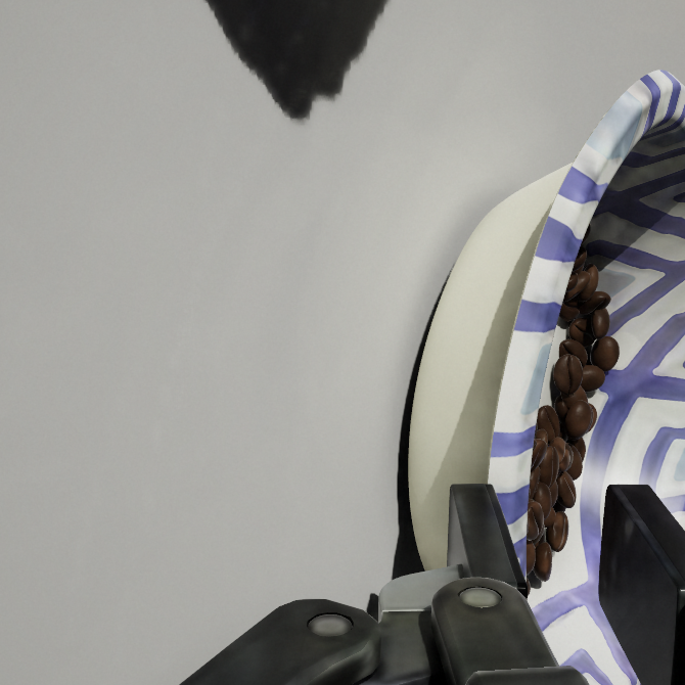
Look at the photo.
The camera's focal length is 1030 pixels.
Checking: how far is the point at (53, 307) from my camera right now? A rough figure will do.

Approx. 13 cm.

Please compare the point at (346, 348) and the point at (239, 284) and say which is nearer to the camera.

The point at (239, 284).

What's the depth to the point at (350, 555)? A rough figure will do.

Approx. 20 cm.

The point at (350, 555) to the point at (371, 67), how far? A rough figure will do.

Approx. 9 cm.

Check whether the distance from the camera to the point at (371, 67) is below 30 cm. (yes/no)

Yes.

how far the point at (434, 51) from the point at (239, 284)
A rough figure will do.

Approx. 7 cm.

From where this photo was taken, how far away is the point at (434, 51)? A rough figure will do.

Approx. 20 cm.

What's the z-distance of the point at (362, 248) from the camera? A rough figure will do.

Approx. 19 cm.

